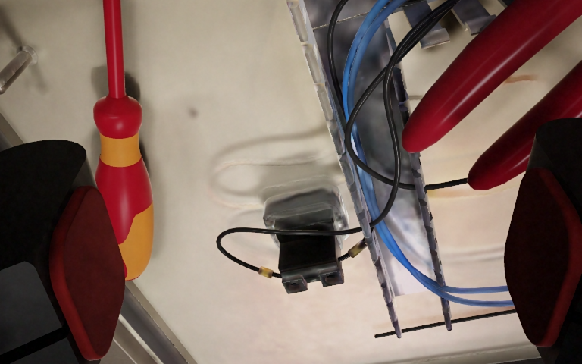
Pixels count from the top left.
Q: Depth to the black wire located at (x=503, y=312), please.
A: approx. 30.2cm
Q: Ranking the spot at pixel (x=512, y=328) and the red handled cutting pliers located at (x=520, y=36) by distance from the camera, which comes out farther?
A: the spot at pixel (x=512, y=328)
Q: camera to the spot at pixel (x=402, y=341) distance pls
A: approx. 33.0cm
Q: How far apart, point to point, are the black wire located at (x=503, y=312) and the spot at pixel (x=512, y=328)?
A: approx. 2.5cm
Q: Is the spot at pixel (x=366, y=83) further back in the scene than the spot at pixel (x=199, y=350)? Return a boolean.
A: false
